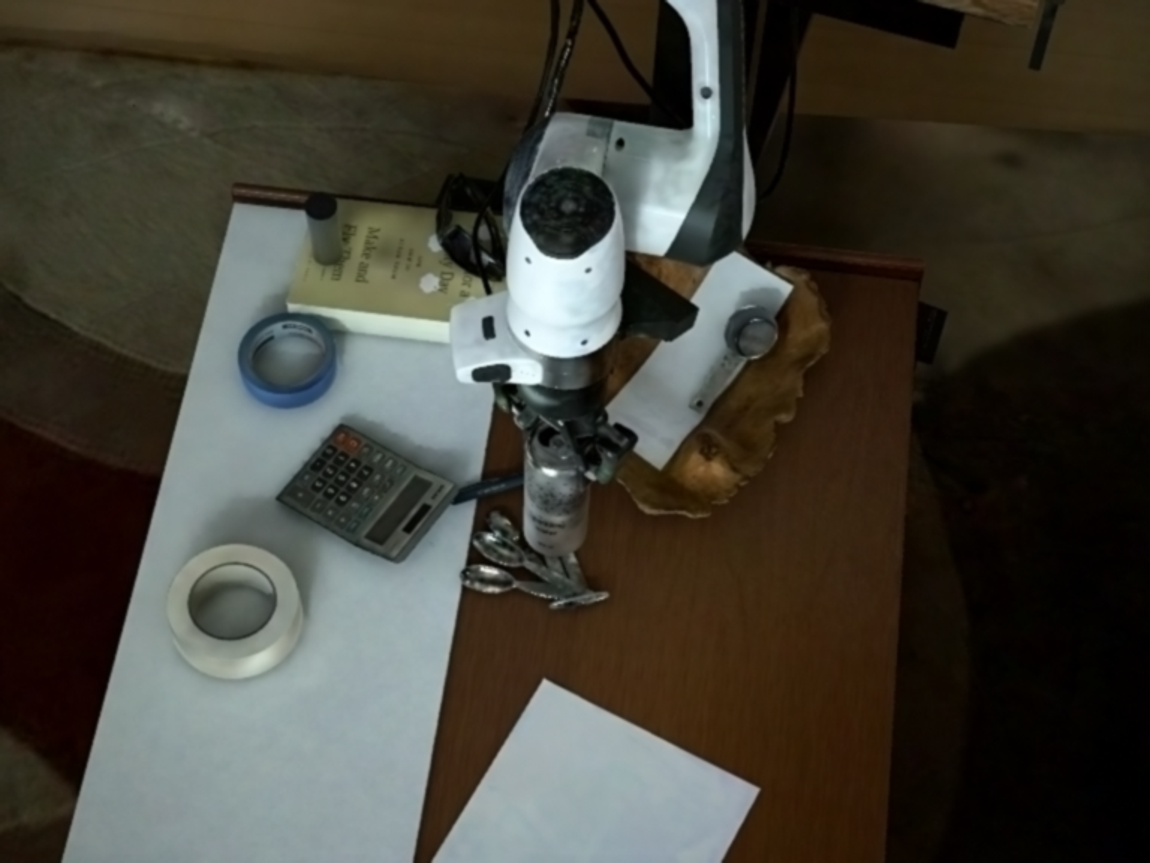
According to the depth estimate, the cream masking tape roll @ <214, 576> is seven feet from the camera.
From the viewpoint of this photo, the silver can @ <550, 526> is six feet away.
